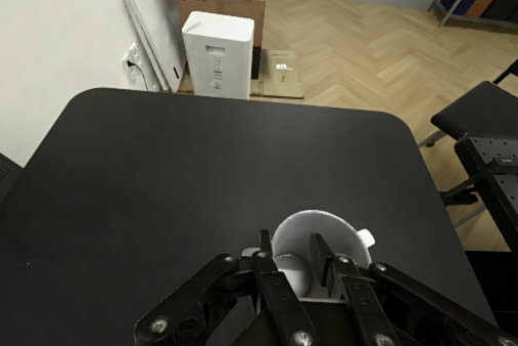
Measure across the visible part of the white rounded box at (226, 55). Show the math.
True span ≈ 35.3 cm
Endpoints: (186, 53), (252, 57)
Apparent span = √((252 − 186)² + (57 − 53)²) = 66 px
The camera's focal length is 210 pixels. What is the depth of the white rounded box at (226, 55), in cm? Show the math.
Distance from the camera = focal length × true span / apparent span = 210 × 35.3 / 66 = 112.3 cm
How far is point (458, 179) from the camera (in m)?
1.370
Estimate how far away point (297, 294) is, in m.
0.270
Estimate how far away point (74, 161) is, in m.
0.347
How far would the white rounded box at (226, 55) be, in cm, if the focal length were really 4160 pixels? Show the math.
Distance from the camera = focal length × true span / apparent span = 4160 × 35.3 / 66 = 2225.0 cm
